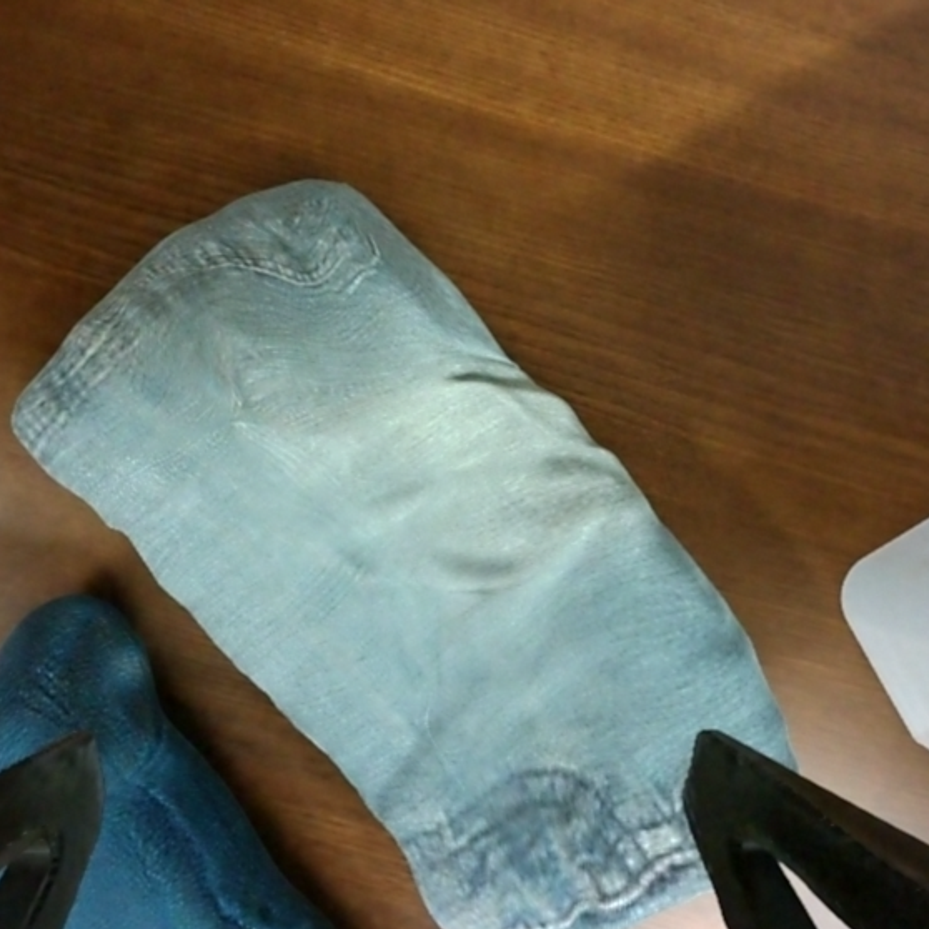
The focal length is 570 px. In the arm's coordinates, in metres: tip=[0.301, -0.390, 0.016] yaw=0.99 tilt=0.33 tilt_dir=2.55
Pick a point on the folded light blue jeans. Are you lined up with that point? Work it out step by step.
Folded light blue jeans: pixel (268, 382)
Where the gripper would land: (400, 622)
Error right in the picture ~ -0.039 m
Error up in the picture ~ 0.075 m
Picture right, in the arm's axes = (cos(yaw), sin(yaw)) = (cos(0.99), sin(0.99)) = (0.549, 0.836)
Picture up, in the arm's axes = (-sin(yaw), cos(yaw)) = (-0.836, 0.549)
Move = error right * picture right + error up * picture up = -0.039 * (0.549, 0.836) + 0.075 * (-0.836, 0.549) = (-0.084, 0.009) m
Goal = tip + move = (0.301, -0.390) + (-0.084, 0.009) = (0.217, -0.381) m
Distance to move = sqrt((-0.084)**2 + 0.009**2) = 0.084 m
Lined up (within 0.02 m)? 0.084 >= 0.02, so no
